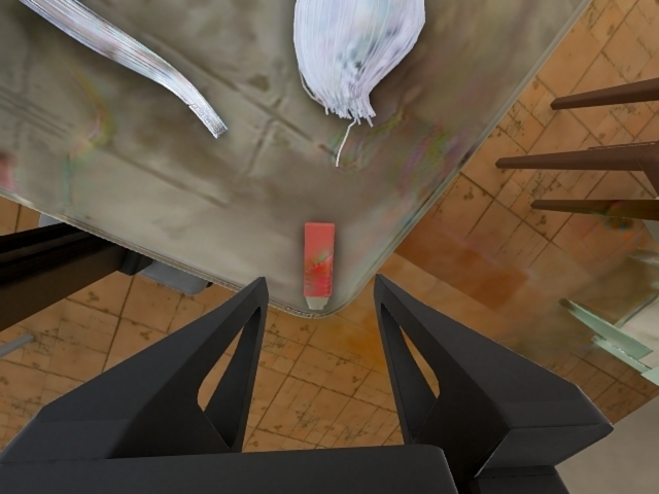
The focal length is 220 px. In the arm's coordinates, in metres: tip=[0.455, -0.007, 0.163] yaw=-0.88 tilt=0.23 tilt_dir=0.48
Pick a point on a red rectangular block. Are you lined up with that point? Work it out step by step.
Red rectangular block: pixel (320, 244)
Going straight down, the gripper lands at: (316, 240)
Gap right in the image ≈ 0.003 m
Gap up in the image ≈ -0.005 m
Image right, in the arm's axes = (cos(yaw), sin(yaw)) = (cos(-0.88), sin(-0.88)) = (0.637, -0.771)
Image up, in the arm's axes = (-sin(yaw), cos(yaw)) = (0.771, 0.637)
Move = gap right × image right + gap up × image up = 0.003 × (0.637, -0.771) + (-0.005) × (0.771, 0.637) = (-0.002, -0.005) m
Target = tip + move = (0.455, -0.007) + (-0.002, -0.005) = (0.453, -0.012) m
Length of the move = √((-0.002)² + (-0.005)²) = 0.005 m
Lined up (within 0.02 m)? 0.005 < 0.02, so yes
